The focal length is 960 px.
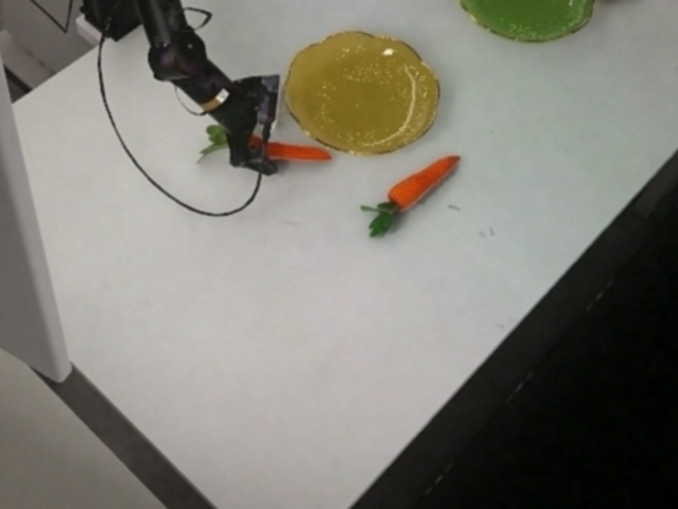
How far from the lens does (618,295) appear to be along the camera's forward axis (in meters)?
2.263

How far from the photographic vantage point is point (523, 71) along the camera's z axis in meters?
1.597

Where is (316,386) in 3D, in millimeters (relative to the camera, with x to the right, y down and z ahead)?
(-30, 176, 1298)

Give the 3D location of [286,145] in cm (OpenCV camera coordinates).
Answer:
(-7.9, -16.5, 145.4)

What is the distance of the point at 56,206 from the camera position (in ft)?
4.612

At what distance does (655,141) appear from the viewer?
154.3 centimetres

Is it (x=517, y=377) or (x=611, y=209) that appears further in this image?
(x=517, y=377)

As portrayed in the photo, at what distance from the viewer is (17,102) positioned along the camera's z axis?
1.493 metres

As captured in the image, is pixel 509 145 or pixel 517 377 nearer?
pixel 509 145

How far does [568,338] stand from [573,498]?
0.362 metres

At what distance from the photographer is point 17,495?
1.203m

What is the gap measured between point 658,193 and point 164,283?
137.8cm

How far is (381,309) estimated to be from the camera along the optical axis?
4.464 feet

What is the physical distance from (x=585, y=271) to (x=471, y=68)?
2.816ft

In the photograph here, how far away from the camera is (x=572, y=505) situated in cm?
201.2

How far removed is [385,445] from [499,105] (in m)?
0.603
